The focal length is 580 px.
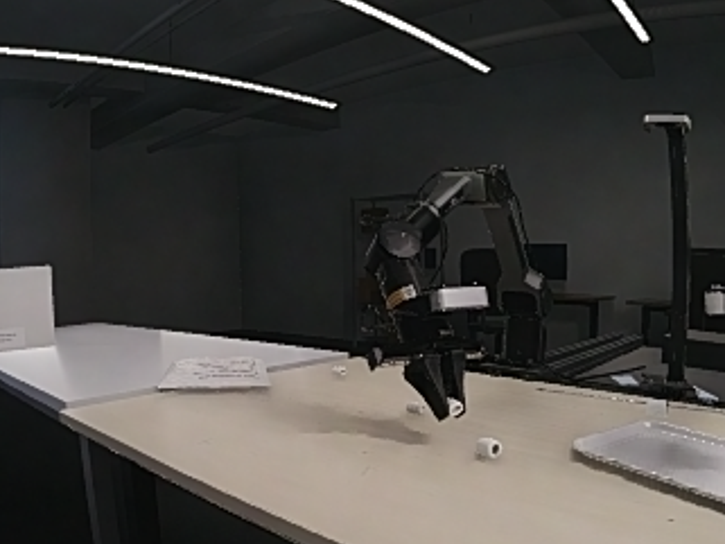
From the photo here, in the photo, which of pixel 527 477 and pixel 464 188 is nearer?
pixel 527 477

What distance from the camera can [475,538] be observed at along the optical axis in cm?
40.3

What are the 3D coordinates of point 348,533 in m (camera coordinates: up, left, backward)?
(-0.201, 0.007, -0.412)

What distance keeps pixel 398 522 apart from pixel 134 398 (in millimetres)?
596

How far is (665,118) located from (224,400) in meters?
0.910

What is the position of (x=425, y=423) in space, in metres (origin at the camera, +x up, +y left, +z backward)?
(-0.197, -0.086, -0.741)

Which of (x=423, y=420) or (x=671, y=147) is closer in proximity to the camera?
(x=423, y=420)

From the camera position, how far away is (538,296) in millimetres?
1042

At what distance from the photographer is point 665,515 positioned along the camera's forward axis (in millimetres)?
427

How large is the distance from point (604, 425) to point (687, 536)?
341 millimetres

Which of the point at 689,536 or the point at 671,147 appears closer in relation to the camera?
the point at 689,536

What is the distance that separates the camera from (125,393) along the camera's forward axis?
0.872 m

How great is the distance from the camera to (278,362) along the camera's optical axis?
1168 millimetres

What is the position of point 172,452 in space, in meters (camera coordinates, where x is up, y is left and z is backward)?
(-0.202, 0.213, -0.600)

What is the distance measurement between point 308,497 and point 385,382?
53.7cm

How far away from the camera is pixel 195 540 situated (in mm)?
1815

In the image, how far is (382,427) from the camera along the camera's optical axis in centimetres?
71.9

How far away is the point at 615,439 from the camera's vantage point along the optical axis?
25.16 inches

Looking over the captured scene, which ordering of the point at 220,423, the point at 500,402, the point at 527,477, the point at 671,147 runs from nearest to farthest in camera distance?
the point at 527,477, the point at 220,423, the point at 500,402, the point at 671,147

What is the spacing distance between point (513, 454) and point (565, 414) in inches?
8.56

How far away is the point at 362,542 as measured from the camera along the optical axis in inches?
15.61

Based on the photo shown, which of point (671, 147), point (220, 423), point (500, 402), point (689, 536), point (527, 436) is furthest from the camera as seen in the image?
point (671, 147)

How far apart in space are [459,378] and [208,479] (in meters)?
0.311
